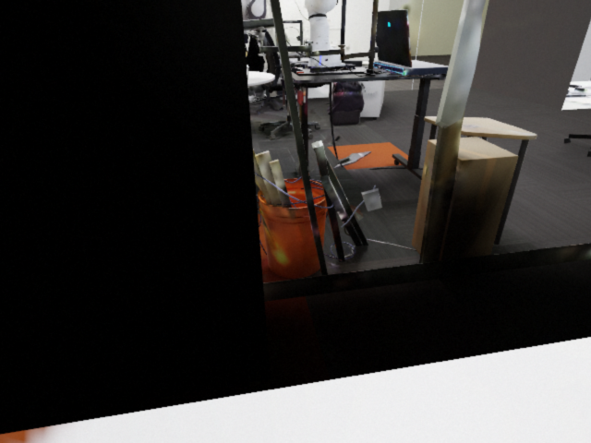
Operator: Which object has the greater depth, the spot at pixel (358, 67) or the slat at pixel (262, 163)?
Robot: spot at pixel (358, 67)
Operator: Order the spot at pixel (118, 312) and the spot at pixel (170, 404) by distance to the camera: which is closest?
Robot: spot at pixel (118, 312)
Operator: Estimate how far the slat at pixel (262, 163) lies from the spot at pixel (358, 67) in the physical scene. Answer in meters. Just the number.
Robot: 1.31
